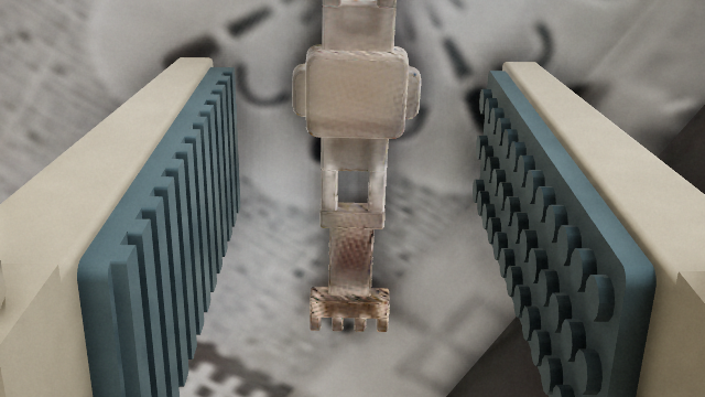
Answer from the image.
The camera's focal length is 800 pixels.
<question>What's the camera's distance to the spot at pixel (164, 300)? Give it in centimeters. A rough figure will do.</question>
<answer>6 cm</answer>
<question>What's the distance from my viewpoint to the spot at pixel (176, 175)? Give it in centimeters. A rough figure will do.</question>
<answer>7 cm</answer>
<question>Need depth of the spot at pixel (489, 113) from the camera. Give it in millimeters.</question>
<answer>94 mm</answer>
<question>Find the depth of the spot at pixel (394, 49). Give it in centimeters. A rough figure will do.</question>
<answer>10 cm</answer>
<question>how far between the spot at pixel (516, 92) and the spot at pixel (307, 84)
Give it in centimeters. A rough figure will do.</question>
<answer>3 cm</answer>
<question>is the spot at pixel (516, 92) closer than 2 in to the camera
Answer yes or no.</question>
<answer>no</answer>
